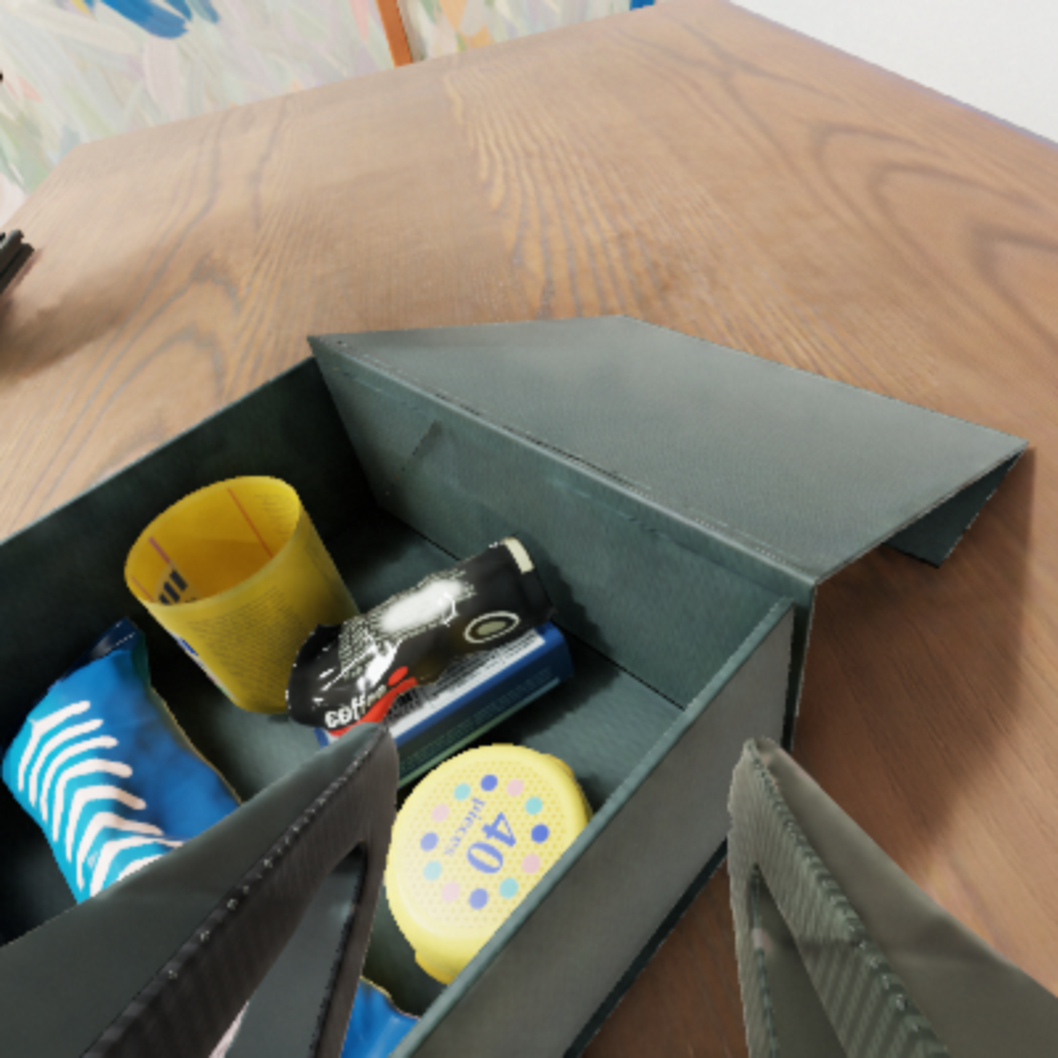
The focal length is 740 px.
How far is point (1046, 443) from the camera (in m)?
0.28
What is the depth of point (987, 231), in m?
0.40
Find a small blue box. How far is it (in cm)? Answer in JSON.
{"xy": [488, 694], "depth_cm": 21.8}
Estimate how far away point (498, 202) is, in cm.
54.5
